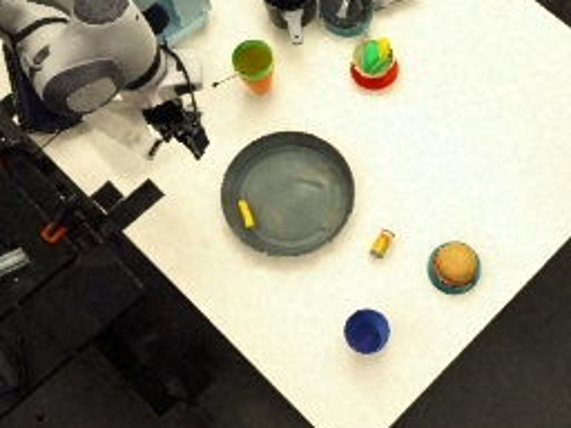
Query: What distance separates the black pot located at x=299, y=10 from the round grey dish located at x=266, y=172, in metres? Leave out the unit.
Result: 0.32
Query: What distance separates the spot at x=152, y=52 from the spot at x=10, y=388, in metres? Leave out the unit.
Result: 0.64
Query: What distance separates the spot at x=199, y=103 from the spot at x=27, y=130, in metres? Leave out the unit.
Result: 0.33
Query: What distance separates the spot at x=92, y=41 from the spot at x=228, y=277, in metres? Leave out the unit.
Result: 0.51
Query: distance from camera to the round grey dish located at x=266, y=172, in metres? Leave out the unit.
Result: 1.38
Query: What depth does the camera see the spot at x=10, y=388 at, in metres? Leave out the unit.
Result: 1.26
